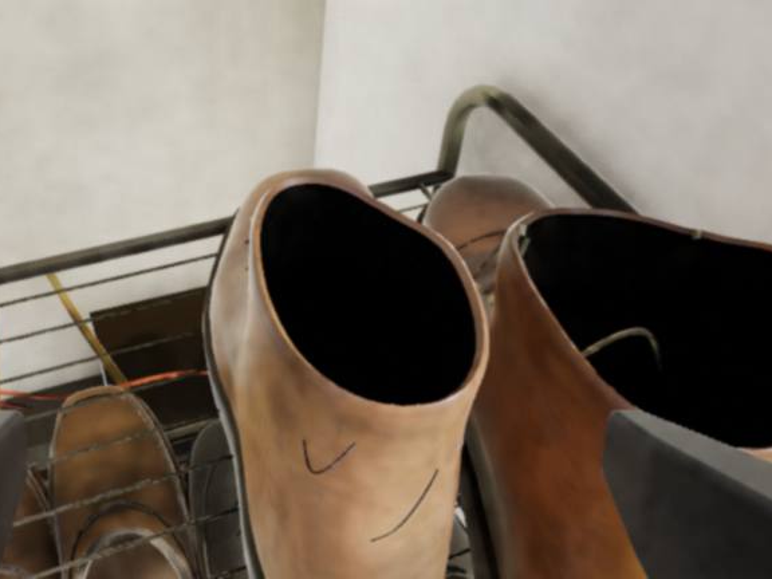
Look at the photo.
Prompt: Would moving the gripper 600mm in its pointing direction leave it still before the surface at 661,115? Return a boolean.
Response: False

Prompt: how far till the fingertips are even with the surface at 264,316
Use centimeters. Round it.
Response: Something like 11cm.

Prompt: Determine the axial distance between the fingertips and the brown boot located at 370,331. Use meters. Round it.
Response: That'd be 0.27m.

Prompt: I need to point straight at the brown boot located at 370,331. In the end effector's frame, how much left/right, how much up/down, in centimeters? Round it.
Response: You'd move 4cm right and 9cm down.

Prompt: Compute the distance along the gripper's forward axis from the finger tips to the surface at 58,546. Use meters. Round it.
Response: Something like 0.31m.

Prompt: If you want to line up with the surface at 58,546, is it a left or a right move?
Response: Pretty sure it's left.

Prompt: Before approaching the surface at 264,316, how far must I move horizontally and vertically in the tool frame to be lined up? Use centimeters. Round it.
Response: Move 1cm left and 2cm down.

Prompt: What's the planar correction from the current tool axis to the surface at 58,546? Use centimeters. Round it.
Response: It's 14cm left and 25cm down.

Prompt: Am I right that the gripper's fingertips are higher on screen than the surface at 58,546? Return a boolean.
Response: True.

